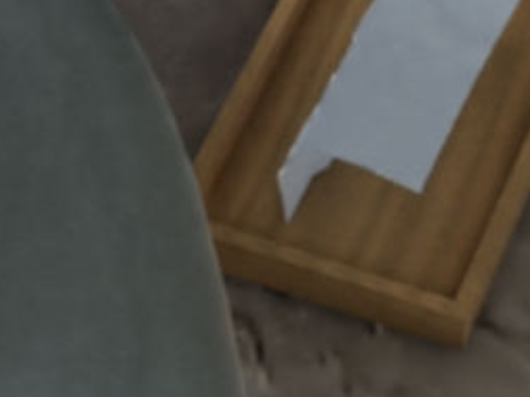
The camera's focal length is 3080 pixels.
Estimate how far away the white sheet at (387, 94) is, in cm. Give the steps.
Physical size ≈ 6.0 cm
Edge pixels: (338, 68), (450, 128)
Size in pixels = √((450 - 338)² + (128 - 68)²) = 127 px
Distance = focal length × physical size / size in pixels = 3080 × 6.0 / 127 = 145.5 cm
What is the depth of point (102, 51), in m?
1.205
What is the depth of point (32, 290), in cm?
111.2
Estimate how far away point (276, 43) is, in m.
1.510
